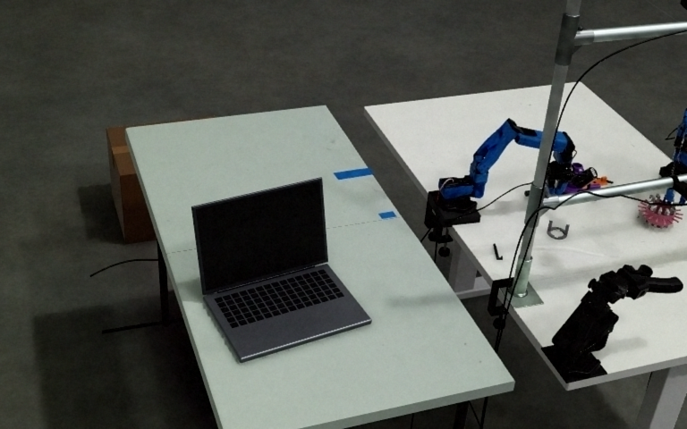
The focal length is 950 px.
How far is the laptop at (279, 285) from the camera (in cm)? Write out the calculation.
Actual size ~ 34.8 cm
Endpoints: (251, 193), (298, 345)
Size in pixels = sqrt((298 - 251)**2 + (345 - 193)**2) = 159 px
Depth = focal length * actual size / size in pixels = 950 * 34.8 / 159 = 207.9 cm
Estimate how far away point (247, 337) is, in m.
2.009
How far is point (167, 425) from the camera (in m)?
2.785
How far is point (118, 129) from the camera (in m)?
3.572
